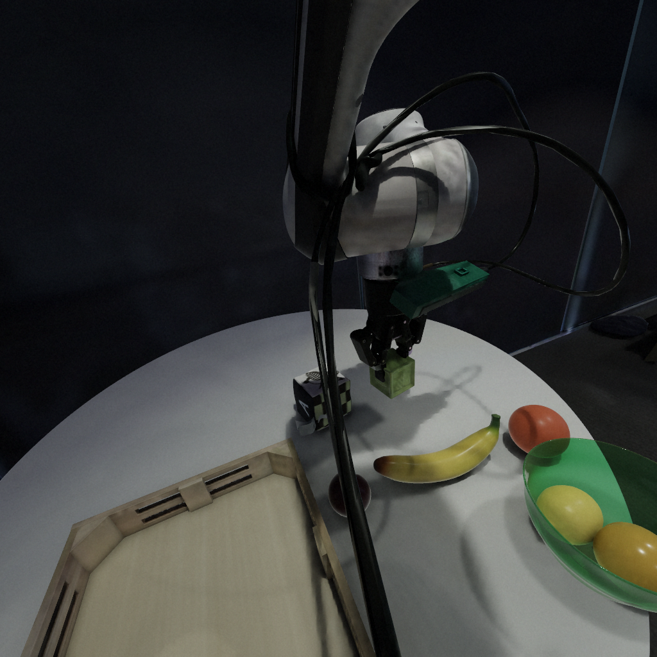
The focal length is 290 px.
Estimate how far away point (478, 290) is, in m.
1.569
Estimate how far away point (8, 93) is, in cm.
71.9
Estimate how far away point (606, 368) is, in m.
1.654
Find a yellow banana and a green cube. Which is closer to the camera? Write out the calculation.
Yellow banana: at (396, 468), depth: about 37.9 cm
Green cube: at (403, 369), depth: about 46.4 cm
Depths: 37.9 < 46.4
Closer to the camera: yellow banana
